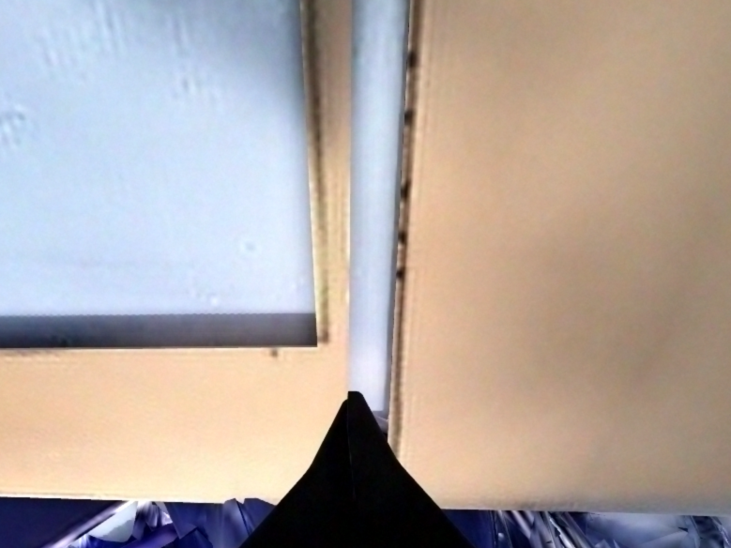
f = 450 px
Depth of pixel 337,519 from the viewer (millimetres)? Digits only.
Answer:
61
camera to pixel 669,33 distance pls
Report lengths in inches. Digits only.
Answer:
5.9
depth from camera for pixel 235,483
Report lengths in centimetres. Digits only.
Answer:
22.3
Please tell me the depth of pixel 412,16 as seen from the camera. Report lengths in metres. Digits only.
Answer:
0.145
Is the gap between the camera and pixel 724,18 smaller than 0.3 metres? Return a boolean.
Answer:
true
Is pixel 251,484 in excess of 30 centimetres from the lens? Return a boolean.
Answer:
false
